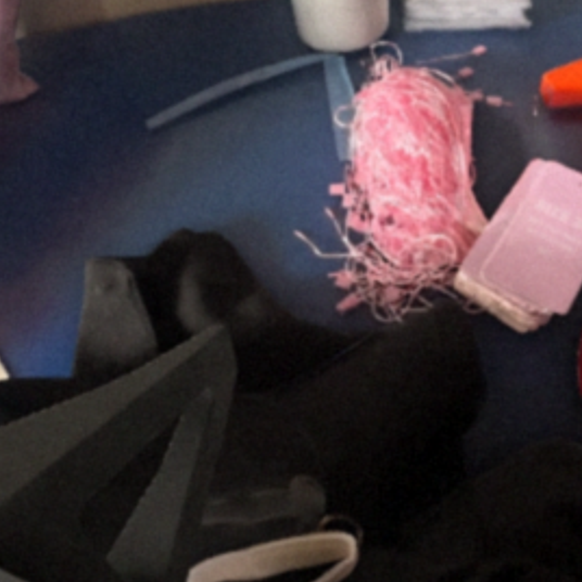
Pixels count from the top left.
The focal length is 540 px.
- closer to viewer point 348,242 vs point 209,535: Point 209,535
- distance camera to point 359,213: 0.312 metres
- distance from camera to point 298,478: 0.196 metres
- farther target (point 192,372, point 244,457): Point 244,457
